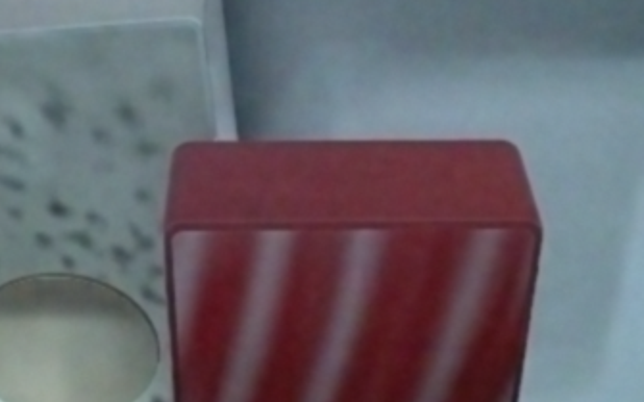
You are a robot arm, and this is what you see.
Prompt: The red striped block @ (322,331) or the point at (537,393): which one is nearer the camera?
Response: The red striped block @ (322,331) is the nearer one.

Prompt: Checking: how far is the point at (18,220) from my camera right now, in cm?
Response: 11.6 cm.

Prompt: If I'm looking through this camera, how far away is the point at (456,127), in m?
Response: Its depth is about 0.139 m.

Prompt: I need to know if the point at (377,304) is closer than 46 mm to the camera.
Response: Nope

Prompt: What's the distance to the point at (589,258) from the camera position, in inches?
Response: The depth is 5.9 in.

